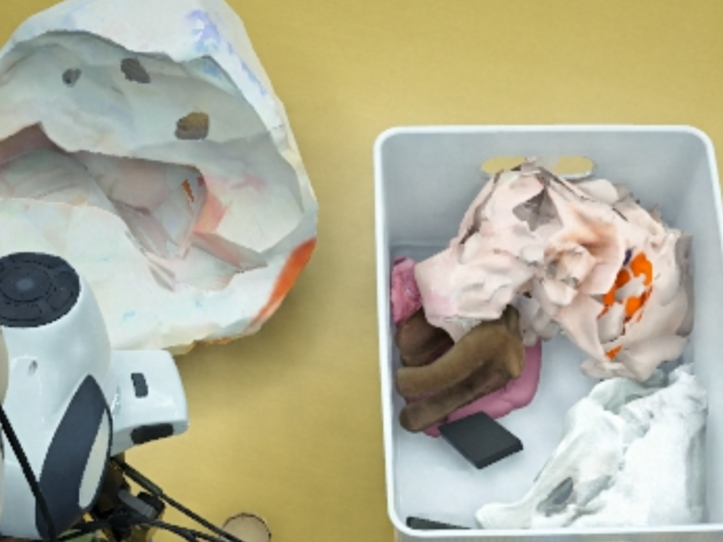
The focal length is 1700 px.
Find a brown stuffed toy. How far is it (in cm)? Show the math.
Location: (492, 342)
Opposite edges: (398, 370), (522, 367)
Apparent size = √((522 − 398)² + (370 − 367)²) = 124 px
Real size ≈ 10.5 cm
Distance = focal length × real size / apparent size = 1700 × 10.5 / 124 = 144.0 cm
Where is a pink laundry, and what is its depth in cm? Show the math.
Location: (528, 244)
Opposite edges: (458, 235), (693, 299)
Apparent size = √((693 − 458)² + (299 − 235)²) = 244 px
Real size ≈ 21.2 cm
Distance = focal length × real size / apparent size = 1700 × 21.2 / 244 = 147.7 cm
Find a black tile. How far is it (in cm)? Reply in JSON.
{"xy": [494, 447], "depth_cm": 145.3}
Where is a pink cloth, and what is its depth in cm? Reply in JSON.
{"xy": [509, 401], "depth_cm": 147.8}
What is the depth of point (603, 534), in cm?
128.9
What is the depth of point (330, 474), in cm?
146.0
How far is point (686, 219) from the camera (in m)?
1.503
